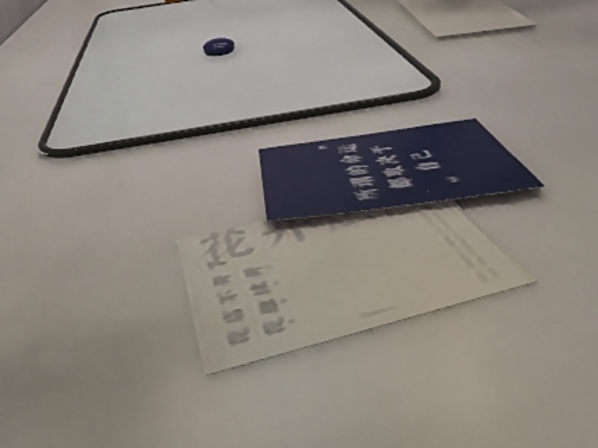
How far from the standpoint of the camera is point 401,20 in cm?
58.2

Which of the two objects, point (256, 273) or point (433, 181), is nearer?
point (256, 273)

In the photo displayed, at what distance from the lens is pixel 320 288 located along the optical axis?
0.26m

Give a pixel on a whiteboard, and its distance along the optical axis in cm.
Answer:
(135,70), 51.8 cm

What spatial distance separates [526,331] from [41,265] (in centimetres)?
22.6

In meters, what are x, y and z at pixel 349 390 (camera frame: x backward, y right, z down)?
(-0.212, 0.018, 0.059)

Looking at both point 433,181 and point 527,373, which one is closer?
point 527,373

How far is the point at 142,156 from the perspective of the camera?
1.245ft

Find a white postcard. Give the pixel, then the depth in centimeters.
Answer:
[472,13], 56.7 centimeters

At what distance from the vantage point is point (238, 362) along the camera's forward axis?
8.87 inches

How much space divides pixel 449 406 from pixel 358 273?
0.07 m

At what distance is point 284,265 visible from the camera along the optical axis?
27.1cm

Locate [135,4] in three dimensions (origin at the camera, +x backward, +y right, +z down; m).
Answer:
(-0.760, -0.223, -0.298)

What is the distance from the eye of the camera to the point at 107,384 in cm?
22.3

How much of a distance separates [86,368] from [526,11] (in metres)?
0.53

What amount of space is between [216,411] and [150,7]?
637 millimetres

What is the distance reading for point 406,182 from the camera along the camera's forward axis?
315mm

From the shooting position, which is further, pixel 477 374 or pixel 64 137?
pixel 64 137

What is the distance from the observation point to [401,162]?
33.7 centimetres
